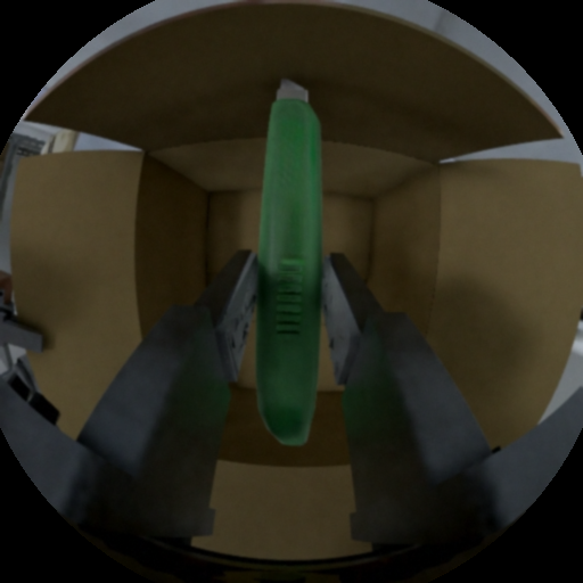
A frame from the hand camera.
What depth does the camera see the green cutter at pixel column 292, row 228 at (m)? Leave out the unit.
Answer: 0.062
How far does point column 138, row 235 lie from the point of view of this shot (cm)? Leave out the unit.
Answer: 13.9
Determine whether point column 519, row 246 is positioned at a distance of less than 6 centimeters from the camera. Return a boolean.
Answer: False
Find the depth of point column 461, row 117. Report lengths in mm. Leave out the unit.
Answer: 54
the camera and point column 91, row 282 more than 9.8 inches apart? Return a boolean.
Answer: False
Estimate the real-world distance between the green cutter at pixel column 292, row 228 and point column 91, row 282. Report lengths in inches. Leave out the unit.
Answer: 6.3
